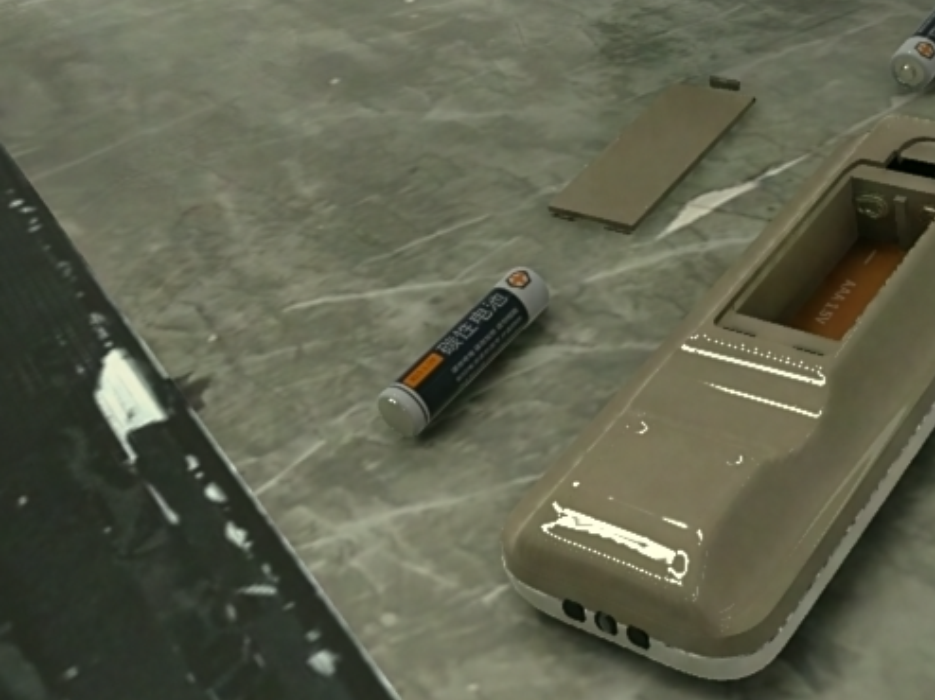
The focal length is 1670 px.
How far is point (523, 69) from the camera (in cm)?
43.1
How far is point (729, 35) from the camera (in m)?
0.426
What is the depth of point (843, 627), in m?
0.260
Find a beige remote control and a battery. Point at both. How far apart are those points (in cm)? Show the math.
Beige remote control: pixel (616, 549), depth ≈ 25.4 cm
Battery: pixel (447, 371), depth ≈ 31.7 cm
Difference in the image plane ≈ 3.6 cm
Depth difference = 31.7 − 25.4 = 6.3 cm
Distance = √(difference in the image plane² + depth difference²) = √(3.6² + 6.3²) = 7.3 cm
